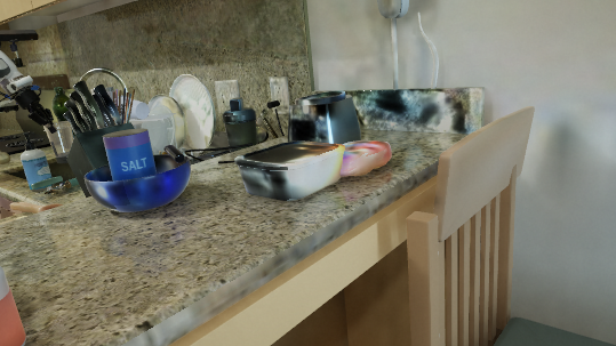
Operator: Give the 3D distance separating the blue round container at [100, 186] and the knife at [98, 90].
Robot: Around 0.434 metres
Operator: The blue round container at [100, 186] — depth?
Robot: Around 0.680 metres
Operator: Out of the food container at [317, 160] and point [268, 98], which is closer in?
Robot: The food container at [317, 160]
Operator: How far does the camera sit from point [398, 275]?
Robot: Around 1.260 metres
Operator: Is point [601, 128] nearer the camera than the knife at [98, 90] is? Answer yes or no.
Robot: Yes
